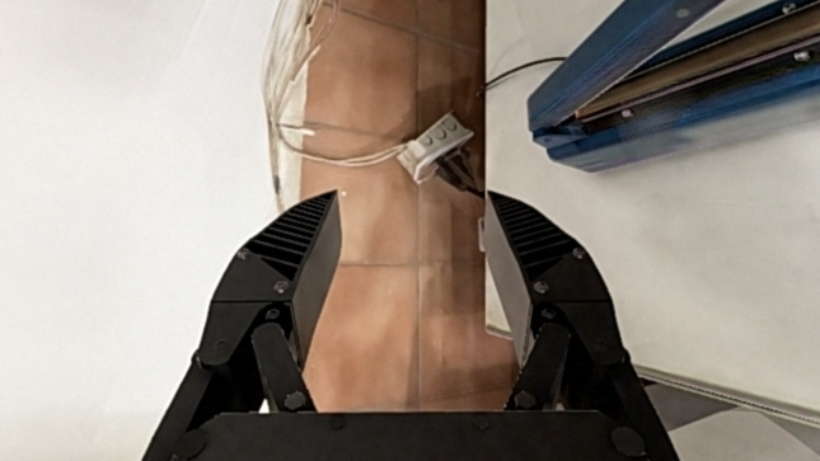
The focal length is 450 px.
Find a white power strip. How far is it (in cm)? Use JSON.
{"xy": [450, 136], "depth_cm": 70.7}
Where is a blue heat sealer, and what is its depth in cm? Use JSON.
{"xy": [755, 65], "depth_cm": 28.7}
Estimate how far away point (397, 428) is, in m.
0.076
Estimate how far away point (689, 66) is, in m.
0.308
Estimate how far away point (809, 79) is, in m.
0.265
